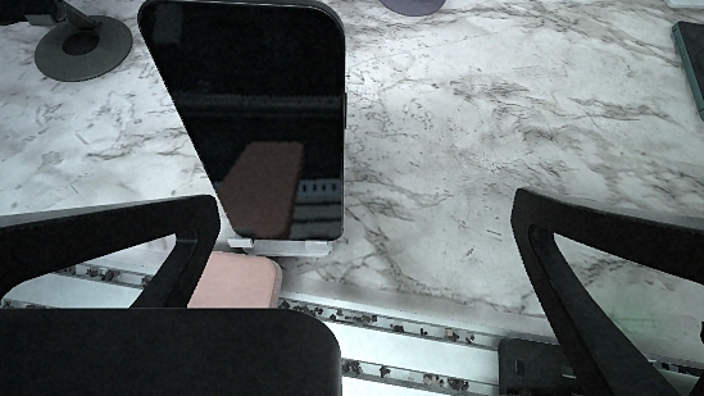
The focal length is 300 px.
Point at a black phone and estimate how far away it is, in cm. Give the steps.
Location: (264, 107)
Endpoints: (179, 116), (347, 116)
Span in pixels = 347 - 179 = 168 px
Actual span: about 7.2 cm
Distance from the camera = focal length * actual span / span in pixels = 300 * 7.2 / 168 = 12.9 cm
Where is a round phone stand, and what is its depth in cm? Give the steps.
Location: (86, 58)
Endpoints: (74, 7), (90, 79)
Span in pixels = sqrt((90 - 74)^2 + (79 - 7)^2) = 74 px
Actual span: about 6.4 cm
Distance from the camera = focal length * actual span / span in pixels = 300 * 6.4 / 74 = 25.9 cm
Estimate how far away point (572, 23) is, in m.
0.348
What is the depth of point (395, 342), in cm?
20.6
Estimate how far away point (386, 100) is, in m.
0.287
